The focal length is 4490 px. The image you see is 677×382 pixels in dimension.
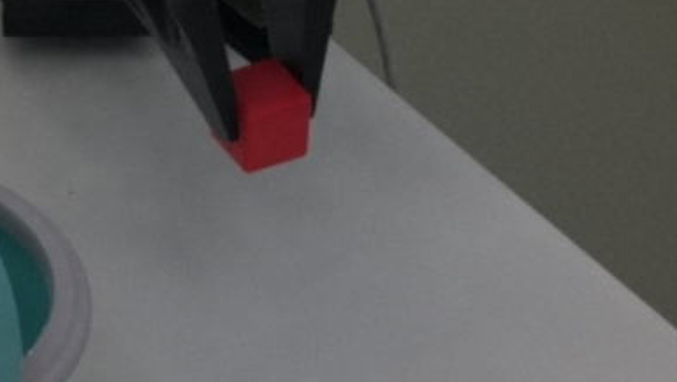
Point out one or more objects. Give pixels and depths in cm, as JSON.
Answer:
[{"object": "red toy block", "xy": [280, 95], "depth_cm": 148.6}]

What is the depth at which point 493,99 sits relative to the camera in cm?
291.3

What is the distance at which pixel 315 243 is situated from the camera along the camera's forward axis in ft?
5.14

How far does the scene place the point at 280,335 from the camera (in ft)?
5.00

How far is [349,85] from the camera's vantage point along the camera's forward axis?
164.3 cm

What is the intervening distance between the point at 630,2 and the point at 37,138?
1.44 m

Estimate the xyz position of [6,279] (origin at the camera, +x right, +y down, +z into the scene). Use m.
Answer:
(-0.095, 0.025, 1.284)

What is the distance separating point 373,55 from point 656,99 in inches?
7.38

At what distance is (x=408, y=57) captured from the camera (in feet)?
9.66

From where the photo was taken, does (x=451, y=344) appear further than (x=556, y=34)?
No

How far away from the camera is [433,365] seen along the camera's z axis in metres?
1.52

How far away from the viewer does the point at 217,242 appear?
5.128ft

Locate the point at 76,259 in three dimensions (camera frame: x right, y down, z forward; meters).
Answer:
(-0.079, 0.021, 1.355)

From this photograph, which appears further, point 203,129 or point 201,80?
point 203,129

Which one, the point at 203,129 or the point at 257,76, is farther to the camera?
the point at 203,129

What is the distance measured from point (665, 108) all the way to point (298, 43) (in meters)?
1.44

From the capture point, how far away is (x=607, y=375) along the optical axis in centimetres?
151.8

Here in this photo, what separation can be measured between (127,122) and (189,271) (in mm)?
89
